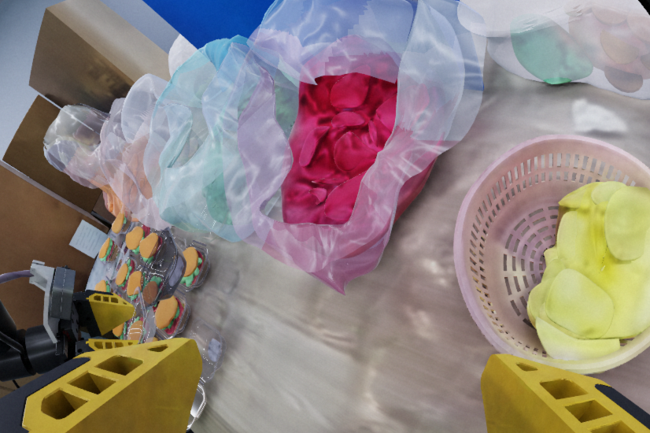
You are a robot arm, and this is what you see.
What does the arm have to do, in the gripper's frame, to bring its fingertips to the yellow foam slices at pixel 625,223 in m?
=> Right by 0.232 meters / up by 0.007 meters / forward by 0.128 meters.
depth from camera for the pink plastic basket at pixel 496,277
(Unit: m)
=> 0.291 meters.
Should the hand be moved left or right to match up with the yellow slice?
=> Right.
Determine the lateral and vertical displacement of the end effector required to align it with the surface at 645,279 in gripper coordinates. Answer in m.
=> Right by 0.236 meters / down by 0.022 meters.
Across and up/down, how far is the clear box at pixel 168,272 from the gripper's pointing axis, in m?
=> Left by 0.212 meters / down by 0.112 meters.
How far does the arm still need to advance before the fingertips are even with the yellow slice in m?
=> 0.103 meters.
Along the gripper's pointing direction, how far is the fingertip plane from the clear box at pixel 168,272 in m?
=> 0.219 meters.
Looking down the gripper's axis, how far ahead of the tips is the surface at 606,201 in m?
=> 0.161 meters.
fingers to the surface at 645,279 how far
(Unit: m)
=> 0.252 meters.
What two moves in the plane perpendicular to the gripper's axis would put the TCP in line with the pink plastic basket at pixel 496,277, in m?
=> Right by 0.145 meters / down by 0.083 meters.
